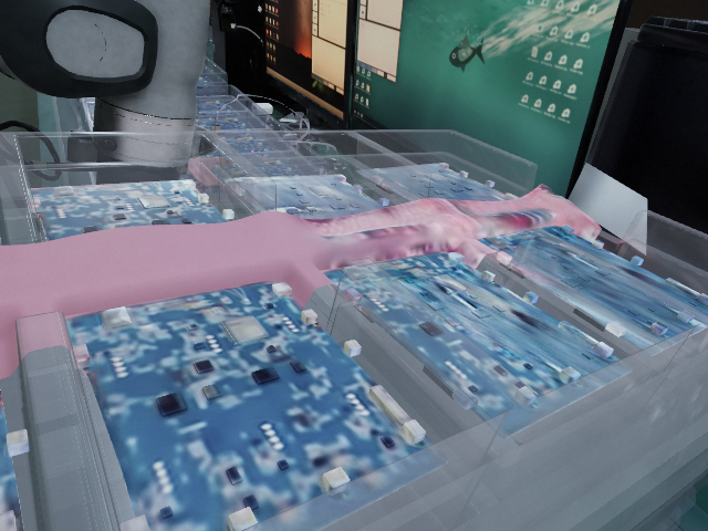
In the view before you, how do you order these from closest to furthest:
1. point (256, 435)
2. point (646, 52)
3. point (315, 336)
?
point (256, 435) → point (315, 336) → point (646, 52)

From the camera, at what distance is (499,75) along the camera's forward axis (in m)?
0.709

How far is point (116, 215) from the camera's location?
33.0cm

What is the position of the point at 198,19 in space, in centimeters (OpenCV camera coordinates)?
(-13.2, -20.9, 43.4)

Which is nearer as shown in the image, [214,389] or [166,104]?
[214,389]

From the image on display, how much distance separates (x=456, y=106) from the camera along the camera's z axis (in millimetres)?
800

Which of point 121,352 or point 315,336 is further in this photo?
point 315,336

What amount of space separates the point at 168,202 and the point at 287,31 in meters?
1.026

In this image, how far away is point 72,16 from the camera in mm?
351

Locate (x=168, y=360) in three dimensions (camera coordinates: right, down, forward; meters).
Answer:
(-0.081, 0.041, 0.223)

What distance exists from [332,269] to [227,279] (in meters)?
0.066

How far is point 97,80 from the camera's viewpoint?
0.380 m

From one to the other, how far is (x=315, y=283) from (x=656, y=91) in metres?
0.365

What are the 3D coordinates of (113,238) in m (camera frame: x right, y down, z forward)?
(-0.132, -0.015, 0.279)

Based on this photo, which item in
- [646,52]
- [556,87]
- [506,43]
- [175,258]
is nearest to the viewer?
[175,258]

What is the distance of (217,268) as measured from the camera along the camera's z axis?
11.01 inches

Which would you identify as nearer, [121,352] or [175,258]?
[121,352]

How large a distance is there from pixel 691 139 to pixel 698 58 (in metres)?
0.065

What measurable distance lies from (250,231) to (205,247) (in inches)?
1.24

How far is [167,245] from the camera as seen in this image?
0.938 feet

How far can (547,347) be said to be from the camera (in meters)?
0.277

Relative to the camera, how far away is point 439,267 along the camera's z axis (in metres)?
0.344

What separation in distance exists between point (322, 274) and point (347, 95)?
863 millimetres
